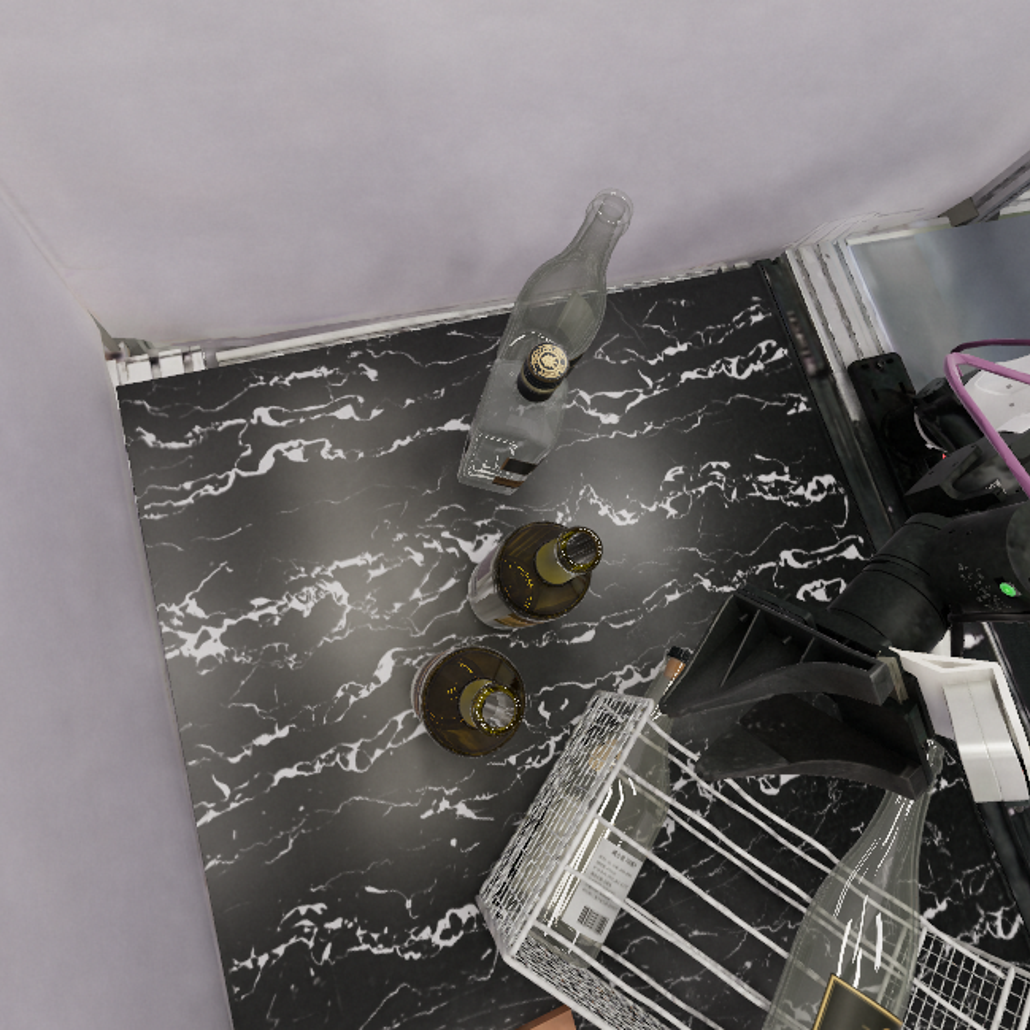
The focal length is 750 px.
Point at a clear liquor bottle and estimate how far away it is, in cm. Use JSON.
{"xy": [510, 411], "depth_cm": 56.8}
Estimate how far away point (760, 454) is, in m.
0.837
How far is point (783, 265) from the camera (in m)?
0.930
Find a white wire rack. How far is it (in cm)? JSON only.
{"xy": [543, 983], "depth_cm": 50.7}
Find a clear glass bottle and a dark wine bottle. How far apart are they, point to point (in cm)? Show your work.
Clear glass bottle: pixel (553, 292), depth: about 62.3 cm
Dark wine bottle: pixel (464, 681), depth: about 49.6 cm
Difference in the image plane: about 28.4 cm
Depth difference = 62.3 - 49.6 = 12.7 cm
Distance = sqrt(difference in the image plane^2 + depth difference^2) = sqrt(28.4^2 + 12.7^2) = 31.1 cm
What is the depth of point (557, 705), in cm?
71.0
